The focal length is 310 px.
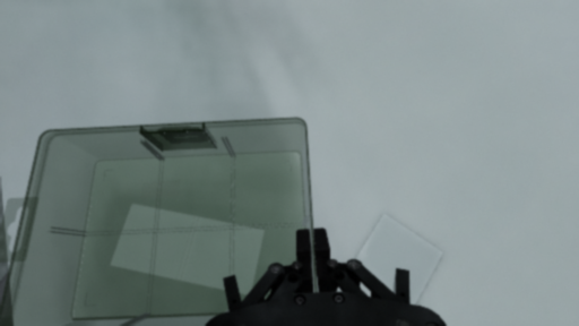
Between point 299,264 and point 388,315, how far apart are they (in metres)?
0.045

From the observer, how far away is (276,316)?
11.9cm

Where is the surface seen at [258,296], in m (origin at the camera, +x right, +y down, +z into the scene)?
(-0.013, 0.057, 0.133)

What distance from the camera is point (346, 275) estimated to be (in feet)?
0.460

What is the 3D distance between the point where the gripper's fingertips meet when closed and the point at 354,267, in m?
0.038

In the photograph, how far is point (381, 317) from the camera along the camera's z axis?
0.117 metres

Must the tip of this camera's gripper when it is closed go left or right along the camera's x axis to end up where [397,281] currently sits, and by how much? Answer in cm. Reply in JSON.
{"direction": "right", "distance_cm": 3.6}

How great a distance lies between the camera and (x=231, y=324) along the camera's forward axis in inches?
4.62

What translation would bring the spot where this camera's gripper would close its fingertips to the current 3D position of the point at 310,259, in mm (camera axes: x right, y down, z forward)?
(-2, 6, -22)

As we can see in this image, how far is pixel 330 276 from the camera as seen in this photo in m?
0.141

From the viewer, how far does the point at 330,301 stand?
0.124m

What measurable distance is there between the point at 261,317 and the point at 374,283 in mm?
51

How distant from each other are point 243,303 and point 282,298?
0.055 ft

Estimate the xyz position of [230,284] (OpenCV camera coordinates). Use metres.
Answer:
(-0.027, 0.056, 0.142)

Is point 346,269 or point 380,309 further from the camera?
point 346,269

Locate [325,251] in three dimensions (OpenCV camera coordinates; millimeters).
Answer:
(18, 45, 157)

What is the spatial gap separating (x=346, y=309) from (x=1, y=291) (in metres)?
0.904

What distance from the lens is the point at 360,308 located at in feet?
0.396

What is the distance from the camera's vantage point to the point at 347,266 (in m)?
0.145

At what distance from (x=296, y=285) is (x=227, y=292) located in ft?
0.101

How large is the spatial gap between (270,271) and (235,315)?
28 millimetres

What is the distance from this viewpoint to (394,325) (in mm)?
114

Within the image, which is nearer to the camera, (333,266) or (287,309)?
(287,309)

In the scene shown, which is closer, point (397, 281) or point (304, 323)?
point (304, 323)
